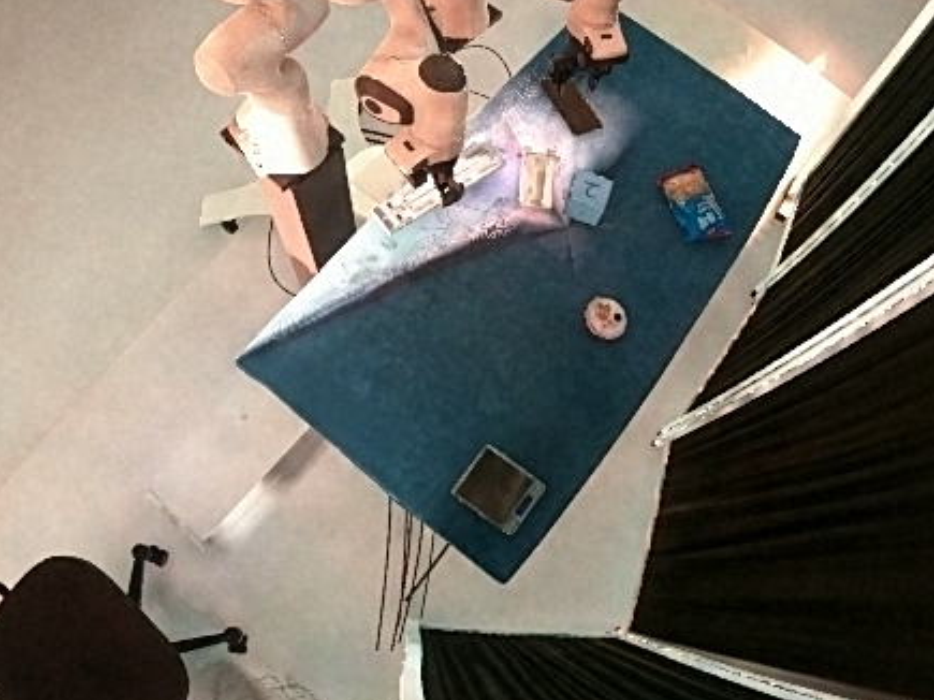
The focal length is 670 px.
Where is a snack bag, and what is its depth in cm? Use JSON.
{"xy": [692, 198], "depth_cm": 123.8}
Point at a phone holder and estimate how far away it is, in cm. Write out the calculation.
Pixel: (542, 183)
Endpoints: (534, 207), (541, 152)
Apparent size = √((541 - 534)² + (207 - 152)²) = 55 px
True size ≈ 10.5 cm
Distance = focal length · true size / apparent size = 670 · 10.5 / 55 = 127.9 cm
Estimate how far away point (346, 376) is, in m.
1.162
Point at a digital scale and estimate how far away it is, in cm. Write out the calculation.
Pixel: (497, 479)
Endpoints: (468, 467), (527, 510)
Apparent size = √((527 - 468)² + (510 - 467)²) = 73 px
True size ≈ 12.4 cm
Distance = focal length · true size / apparent size = 670 · 12.4 / 73 = 113.8 cm
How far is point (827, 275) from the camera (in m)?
1.281
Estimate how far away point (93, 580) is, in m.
1.295
